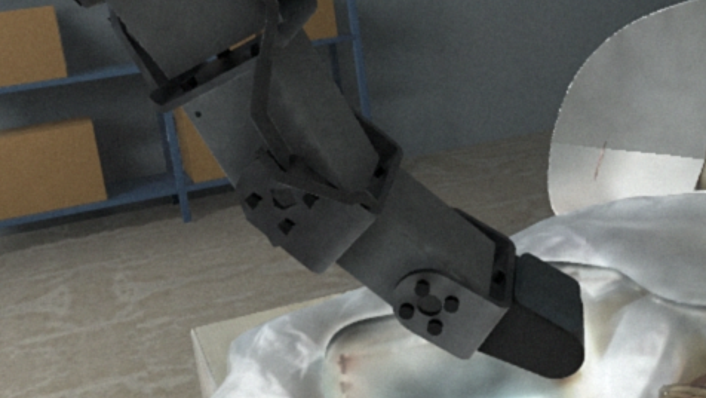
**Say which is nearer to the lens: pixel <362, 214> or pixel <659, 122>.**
pixel <362, 214>

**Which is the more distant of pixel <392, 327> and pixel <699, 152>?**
pixel <699, 152>

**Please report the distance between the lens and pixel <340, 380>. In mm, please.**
337

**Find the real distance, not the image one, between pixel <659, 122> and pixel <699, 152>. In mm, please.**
28

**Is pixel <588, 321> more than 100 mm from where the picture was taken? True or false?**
true

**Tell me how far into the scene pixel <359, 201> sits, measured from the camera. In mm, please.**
210

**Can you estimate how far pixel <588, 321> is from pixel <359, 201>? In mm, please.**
145

